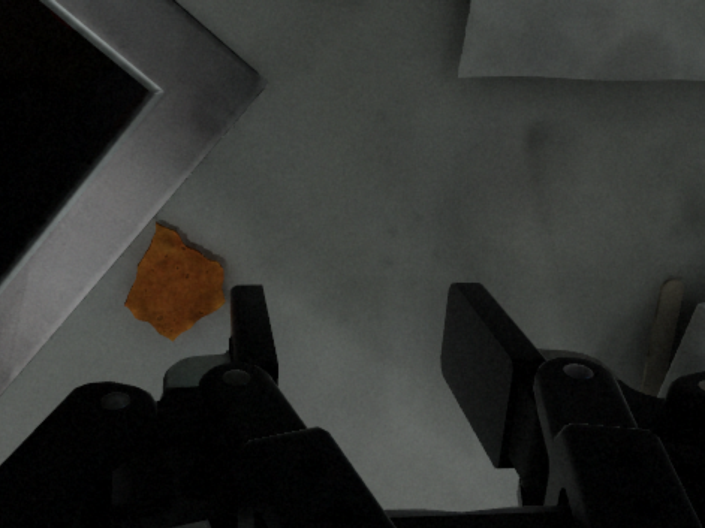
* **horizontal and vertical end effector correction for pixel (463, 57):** right 24 millimeters; up 53 millimeters
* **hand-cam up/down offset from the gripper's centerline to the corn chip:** up 4 millimeters
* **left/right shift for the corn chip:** left 40 millimeters
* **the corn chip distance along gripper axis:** 23 millimeters
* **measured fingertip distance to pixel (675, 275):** 87 millimeters
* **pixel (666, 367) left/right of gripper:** right
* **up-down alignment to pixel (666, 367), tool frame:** down 24 millimeters
